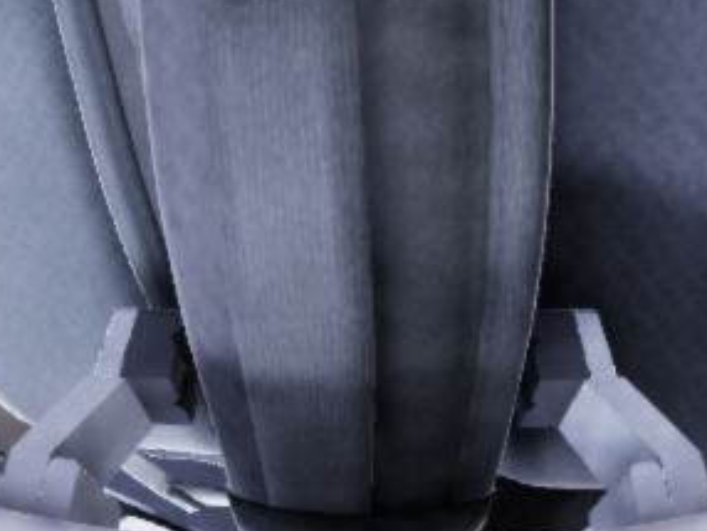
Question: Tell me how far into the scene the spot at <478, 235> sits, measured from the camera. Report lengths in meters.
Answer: Around 0.086 metres

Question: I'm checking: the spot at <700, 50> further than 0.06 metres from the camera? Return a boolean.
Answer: True

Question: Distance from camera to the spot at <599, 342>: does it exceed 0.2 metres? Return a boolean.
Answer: False

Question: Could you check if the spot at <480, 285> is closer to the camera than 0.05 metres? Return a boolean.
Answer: False

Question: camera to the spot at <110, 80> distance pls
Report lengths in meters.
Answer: Around 0.105 metres

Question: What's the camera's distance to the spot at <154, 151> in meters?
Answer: Around 0.086 metres

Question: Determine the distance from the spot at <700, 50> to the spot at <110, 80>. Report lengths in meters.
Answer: Around 0.111 metres

